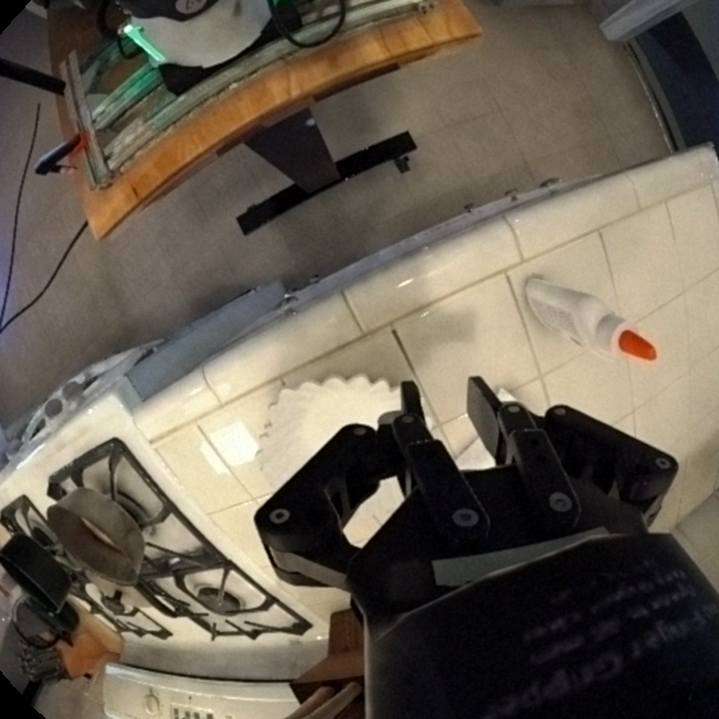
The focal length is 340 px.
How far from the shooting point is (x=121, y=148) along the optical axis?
316mm

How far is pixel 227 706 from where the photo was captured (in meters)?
0.368

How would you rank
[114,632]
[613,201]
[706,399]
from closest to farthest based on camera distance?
[613,201] < [706,399] < [114,632]

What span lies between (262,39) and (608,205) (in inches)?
16.19

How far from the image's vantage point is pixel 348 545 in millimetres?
83

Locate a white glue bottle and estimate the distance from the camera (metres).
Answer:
(551, 303), 0.230 metres

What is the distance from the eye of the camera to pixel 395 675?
3.8 centimetres

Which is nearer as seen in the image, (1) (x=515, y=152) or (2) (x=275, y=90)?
(2) (x=275, y=90)

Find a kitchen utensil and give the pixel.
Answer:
(330, 708)

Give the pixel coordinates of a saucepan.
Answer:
(109, 550)

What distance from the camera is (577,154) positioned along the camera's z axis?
97.7cm

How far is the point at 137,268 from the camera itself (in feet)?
3.840

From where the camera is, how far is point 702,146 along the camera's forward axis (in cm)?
20.3

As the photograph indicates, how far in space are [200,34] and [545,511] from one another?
0.430 metres

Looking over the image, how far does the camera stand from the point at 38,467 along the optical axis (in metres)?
0.380

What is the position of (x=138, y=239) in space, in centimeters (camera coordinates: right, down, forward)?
(-89.3, -47.0, 113.2)

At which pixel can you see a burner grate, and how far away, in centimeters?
[55,487], 38.0 centimeters

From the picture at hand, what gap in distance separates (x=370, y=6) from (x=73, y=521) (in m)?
0.799

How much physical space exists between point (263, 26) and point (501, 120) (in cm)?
107.4

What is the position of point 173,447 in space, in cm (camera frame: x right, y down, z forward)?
(-21.0, 9.8, 34.1)

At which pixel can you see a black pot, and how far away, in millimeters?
[66,574], 441 millimeters

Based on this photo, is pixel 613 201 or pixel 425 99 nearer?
pixel 613 201
